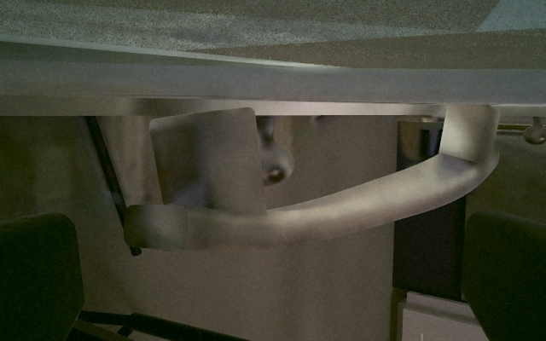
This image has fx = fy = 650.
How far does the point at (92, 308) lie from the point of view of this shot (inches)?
roughly 42.5 inches
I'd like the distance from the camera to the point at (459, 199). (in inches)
roughly 66.9 inches
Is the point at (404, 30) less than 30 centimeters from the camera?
yes
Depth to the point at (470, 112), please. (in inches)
roughly 6.6 inches
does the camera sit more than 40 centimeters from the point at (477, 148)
no
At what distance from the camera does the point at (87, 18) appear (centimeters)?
roughly 11.7 centimeters
